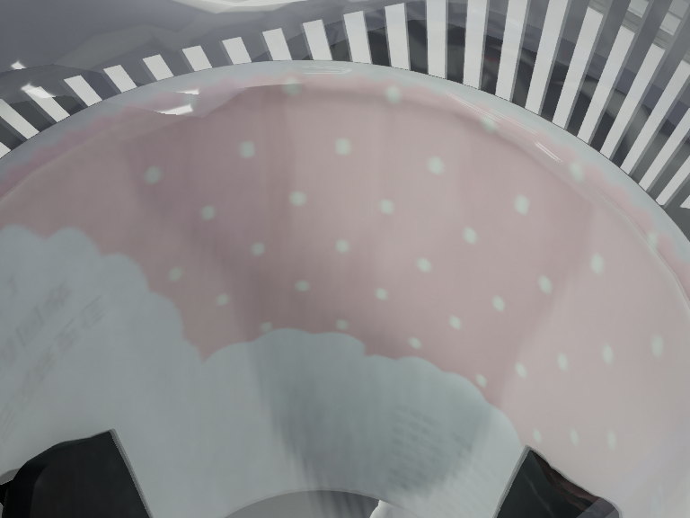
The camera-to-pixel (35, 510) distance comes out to 78 mm.
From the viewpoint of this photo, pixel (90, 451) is 93 mm away.
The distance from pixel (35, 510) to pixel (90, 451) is 16 mm.
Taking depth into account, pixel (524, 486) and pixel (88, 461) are 55 mm apart.
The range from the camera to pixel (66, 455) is 86 mm.
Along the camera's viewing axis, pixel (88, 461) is 93 mm out.
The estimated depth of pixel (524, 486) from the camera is 102 mm.
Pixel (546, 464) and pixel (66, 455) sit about 56 mm from each other.
